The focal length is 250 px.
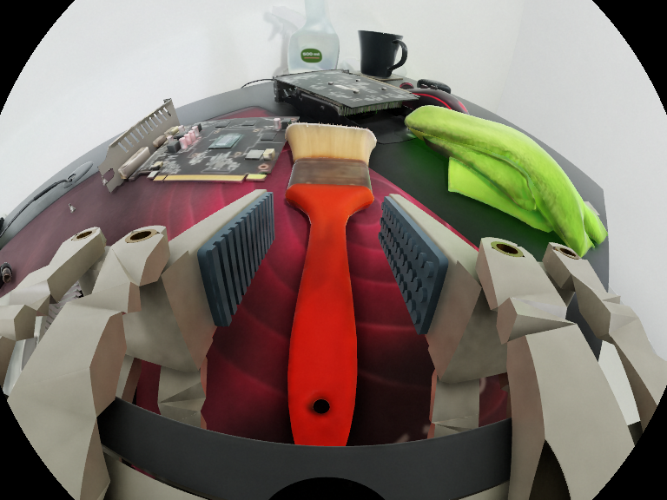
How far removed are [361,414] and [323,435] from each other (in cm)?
1.9

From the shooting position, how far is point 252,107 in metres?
0.270

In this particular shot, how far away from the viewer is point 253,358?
8.7 cm

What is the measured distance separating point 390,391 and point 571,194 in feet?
0.633

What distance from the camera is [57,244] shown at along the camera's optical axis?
11.6cm

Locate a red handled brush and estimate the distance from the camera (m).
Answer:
(326, 165), 0.148 m

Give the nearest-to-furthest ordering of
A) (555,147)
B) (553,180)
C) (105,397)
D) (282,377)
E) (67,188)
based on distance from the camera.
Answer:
1. (105,397)
2. (282,377)
3. (553,180)
4. (67,188)
5. (555,147)

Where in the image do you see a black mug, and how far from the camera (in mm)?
(372, 58), 389 mm

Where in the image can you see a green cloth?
(505, 181)

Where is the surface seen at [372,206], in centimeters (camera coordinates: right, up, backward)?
(2.3, 2.6, -14.7)

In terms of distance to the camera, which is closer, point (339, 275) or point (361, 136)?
point (339, 275)

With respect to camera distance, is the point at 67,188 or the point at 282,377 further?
the point at 67,188

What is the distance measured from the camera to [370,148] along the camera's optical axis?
172 mm

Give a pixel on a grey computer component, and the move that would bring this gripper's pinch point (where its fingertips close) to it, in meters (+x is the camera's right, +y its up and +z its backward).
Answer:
(175,154), offset (-0.140, 0.073, -0.086)

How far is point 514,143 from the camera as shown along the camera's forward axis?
145mm

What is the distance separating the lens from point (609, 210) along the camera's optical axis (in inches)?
31.78

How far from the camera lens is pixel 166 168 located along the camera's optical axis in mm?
168

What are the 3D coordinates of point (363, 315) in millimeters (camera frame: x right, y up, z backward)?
(13, -28, -102)

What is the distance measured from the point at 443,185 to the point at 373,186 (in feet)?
0.194

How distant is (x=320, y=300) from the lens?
0.092 meters

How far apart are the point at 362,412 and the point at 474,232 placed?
0.126 meters
